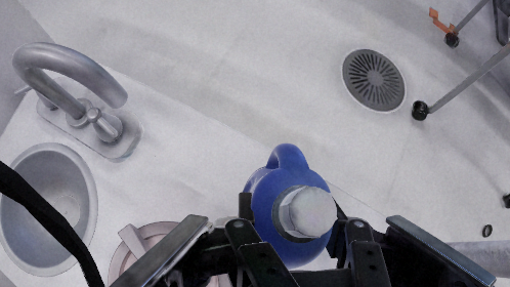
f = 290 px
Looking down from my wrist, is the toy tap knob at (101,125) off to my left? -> Yep
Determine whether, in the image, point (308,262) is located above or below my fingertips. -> Below.
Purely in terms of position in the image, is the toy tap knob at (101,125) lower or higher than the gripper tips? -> Higher.
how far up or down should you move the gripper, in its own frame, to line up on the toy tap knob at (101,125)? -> 3.5 centimetres up.
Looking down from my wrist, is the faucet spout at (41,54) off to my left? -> Yep
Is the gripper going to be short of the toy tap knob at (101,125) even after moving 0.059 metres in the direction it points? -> Yep
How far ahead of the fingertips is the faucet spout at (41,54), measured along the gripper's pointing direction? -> About 1.8 centimetres.
